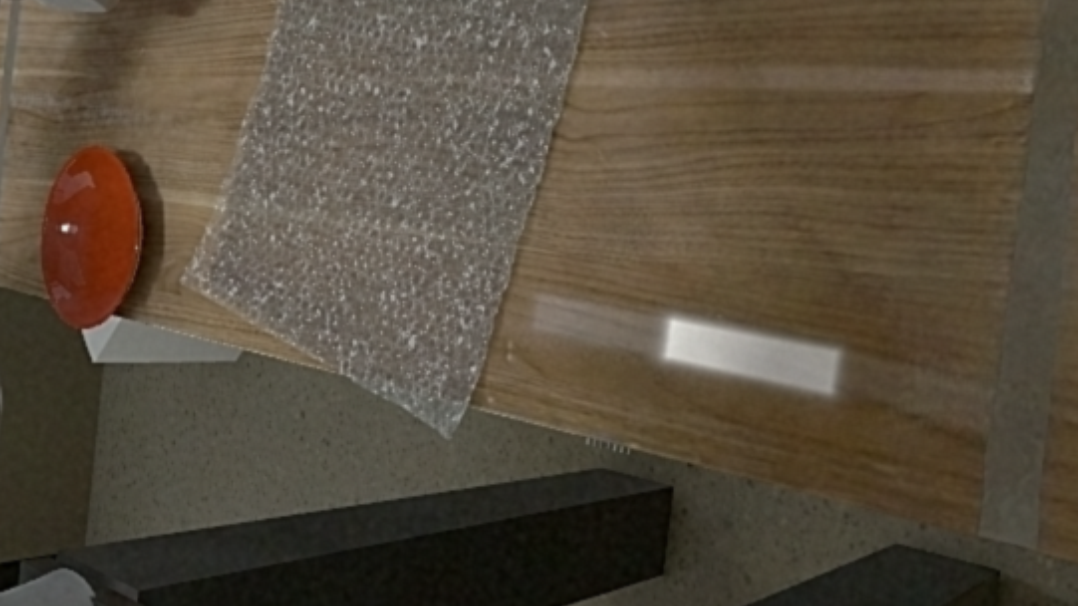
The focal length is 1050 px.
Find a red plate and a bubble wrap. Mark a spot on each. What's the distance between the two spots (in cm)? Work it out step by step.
Red plate: at (108, 258), depth ≈ 95.0 cm
Bubble wrap: at (365, 254), depth ≈ 75.6 cm
Offset in the image plane ≈ 28.3 cm
Depth offset = 95.0 - 75.6 = 19.4 cm
Straight-line distance = √(offset in the image plane² + depth offset²) = √(28.3² + 19.4²) = 34.3 cm
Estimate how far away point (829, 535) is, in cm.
148.0
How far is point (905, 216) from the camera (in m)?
0.53
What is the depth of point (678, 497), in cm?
162.4
